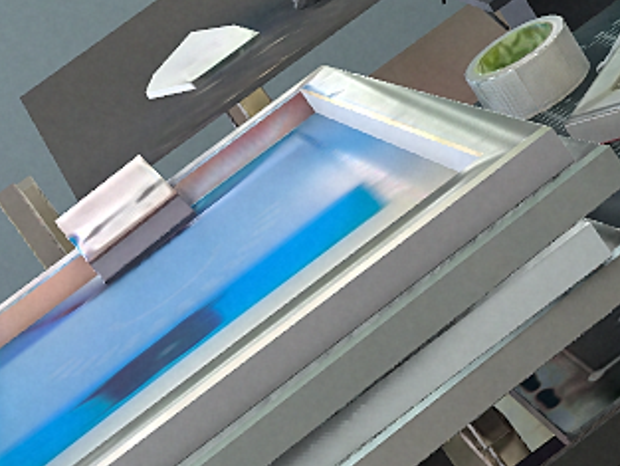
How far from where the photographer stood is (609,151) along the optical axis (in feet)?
3.239

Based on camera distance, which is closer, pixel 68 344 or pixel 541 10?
pixel 68 344

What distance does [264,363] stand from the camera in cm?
97.4

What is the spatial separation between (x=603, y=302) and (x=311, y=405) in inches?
6.94

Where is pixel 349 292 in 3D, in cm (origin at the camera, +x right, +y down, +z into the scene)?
(2.2, 3.3, 97.7)

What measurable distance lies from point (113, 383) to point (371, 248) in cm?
28.9

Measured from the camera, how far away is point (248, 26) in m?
2.413

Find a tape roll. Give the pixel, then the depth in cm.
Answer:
(549, 46), 150.8 cm

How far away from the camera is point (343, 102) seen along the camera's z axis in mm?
1406

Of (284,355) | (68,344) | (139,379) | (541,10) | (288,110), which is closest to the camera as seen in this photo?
(284,355)

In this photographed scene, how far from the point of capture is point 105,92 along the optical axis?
8.487ft

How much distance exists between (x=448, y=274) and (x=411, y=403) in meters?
0.075

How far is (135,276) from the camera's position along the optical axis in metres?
1.468

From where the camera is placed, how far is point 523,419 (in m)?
2.838

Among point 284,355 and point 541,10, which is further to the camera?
point 541,10

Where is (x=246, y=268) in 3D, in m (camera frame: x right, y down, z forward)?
(-0.045, 0.025, 1.252)

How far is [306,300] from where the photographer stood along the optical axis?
987 mm

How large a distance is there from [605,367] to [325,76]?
0.532 m
